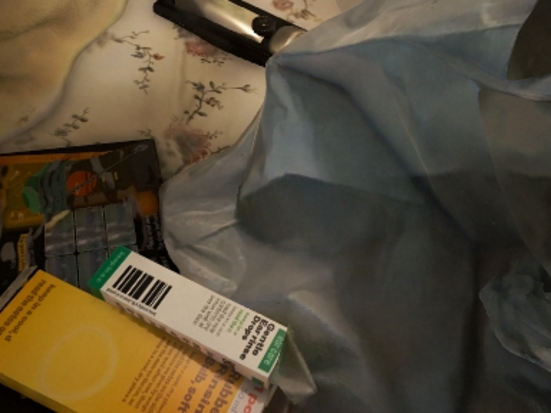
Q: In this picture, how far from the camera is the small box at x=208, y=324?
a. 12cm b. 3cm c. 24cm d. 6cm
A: c.
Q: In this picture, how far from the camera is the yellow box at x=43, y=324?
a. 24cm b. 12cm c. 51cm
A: a.
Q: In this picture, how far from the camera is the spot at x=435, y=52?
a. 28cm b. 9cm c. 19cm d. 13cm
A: c.
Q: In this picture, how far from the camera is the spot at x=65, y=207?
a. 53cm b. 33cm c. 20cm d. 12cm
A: b.
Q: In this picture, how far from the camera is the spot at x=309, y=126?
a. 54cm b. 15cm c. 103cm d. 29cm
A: d.
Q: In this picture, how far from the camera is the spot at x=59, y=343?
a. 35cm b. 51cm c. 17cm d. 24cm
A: d.
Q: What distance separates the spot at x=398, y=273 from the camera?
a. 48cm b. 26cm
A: b.
